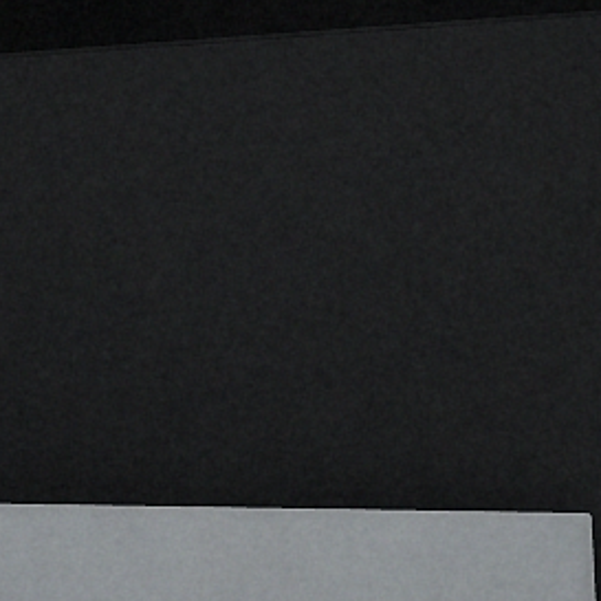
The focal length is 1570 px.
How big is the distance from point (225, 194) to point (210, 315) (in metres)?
0.027

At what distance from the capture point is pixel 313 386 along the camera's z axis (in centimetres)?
26.7

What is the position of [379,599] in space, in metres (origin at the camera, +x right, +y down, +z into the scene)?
(0.012, 0.045, 0.238)

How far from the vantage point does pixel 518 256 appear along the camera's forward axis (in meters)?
0.279

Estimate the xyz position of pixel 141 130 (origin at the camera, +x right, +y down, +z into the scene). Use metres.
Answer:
(-0.030, -0.032, 0.301)

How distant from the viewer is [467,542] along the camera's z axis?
0.242m

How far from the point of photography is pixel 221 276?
11.05 inches

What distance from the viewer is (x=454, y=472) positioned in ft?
0.840

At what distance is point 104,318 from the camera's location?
277 millimetres

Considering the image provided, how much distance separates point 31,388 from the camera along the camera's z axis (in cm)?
27.0

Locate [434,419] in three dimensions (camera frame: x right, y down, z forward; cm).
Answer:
(2.2, 2.0, 26.2)

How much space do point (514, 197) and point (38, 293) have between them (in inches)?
3.44

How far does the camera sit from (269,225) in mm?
286

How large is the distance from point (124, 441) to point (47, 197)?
0.055 m

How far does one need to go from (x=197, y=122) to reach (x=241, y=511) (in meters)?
0.086

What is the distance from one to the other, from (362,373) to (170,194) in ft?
0.173

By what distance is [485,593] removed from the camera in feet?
0.779
